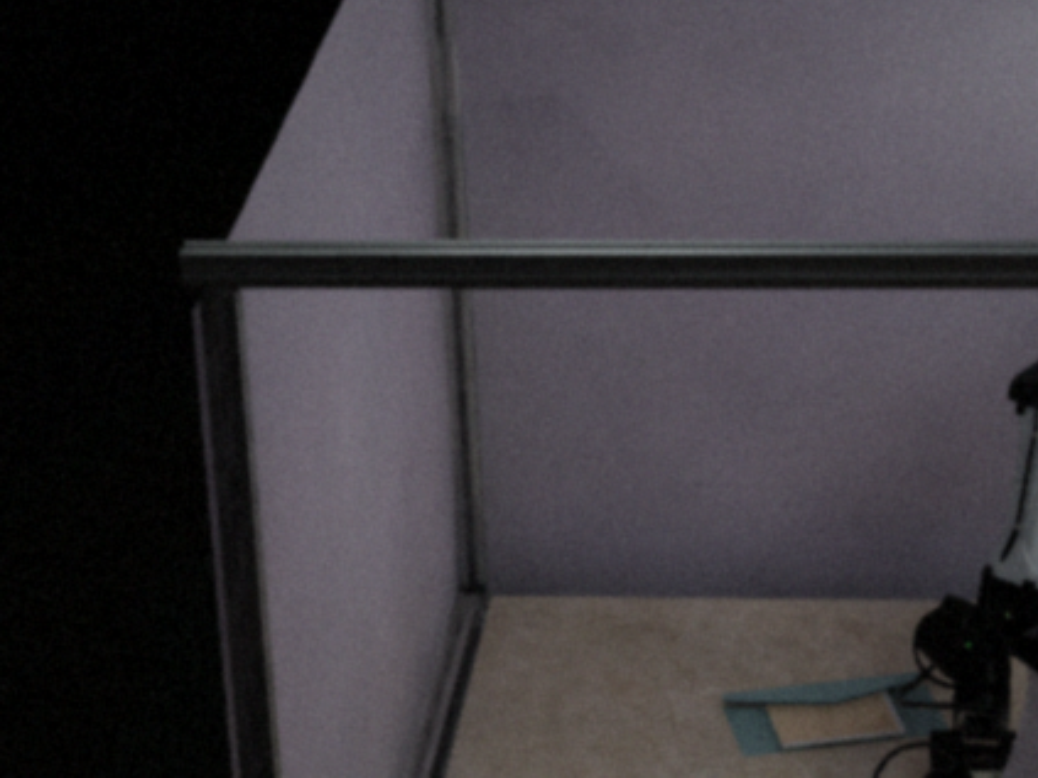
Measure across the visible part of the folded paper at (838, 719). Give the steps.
True span ~ 13.0 cm
Edges: (775, 727), (898, 713)
Apparent span = sqrt((898 - 775)**2 + (727 - 713)**2) = 124 px
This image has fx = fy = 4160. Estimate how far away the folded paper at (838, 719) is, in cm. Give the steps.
Depth = focal length * true span / apparent span = 4160 * 13.0 / 124 = 436.1 cm
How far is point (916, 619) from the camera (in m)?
4.558
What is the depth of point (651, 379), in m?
4.623
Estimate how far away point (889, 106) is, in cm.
446.9
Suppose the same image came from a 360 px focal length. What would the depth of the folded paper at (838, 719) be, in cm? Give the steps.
Depth = focal length * true span / apparent span = 360 * 13.0 / 124 = 37.7 cm
